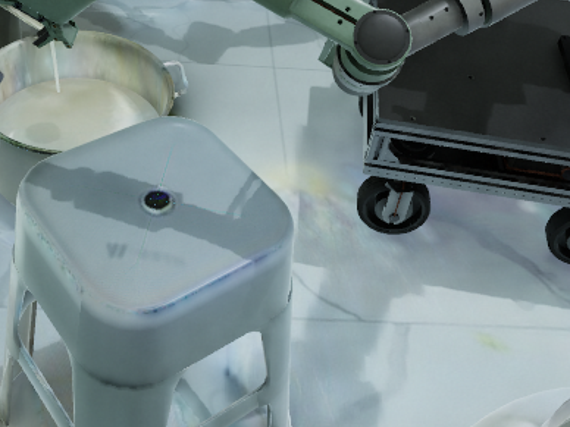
[request] Find the distance between the grey plastic stool at [132, 228] and the spot at [166, 231]. (in m)
[reply] 0.04 metres
[request] The steel pot at [97, 47] from the spot at [81, 77], distance in m?
[reply] 0.09 metres
[request] Tell me the distance between the camera and the grey plastic stool at [132, 228]. (in m)
[reply] 0.99 metres
[request] So how far away from us is the spot at [422, 106] in this picture in m?
[reply] 1.48 metres
[request] In this picture, how far from the camera is the steel pot at [97, 47] in m?
[reply] 1.80 metres
[request] Estimate the camera's range to the spot at [166, 231]. (in m)
[reply] 0.99 metres
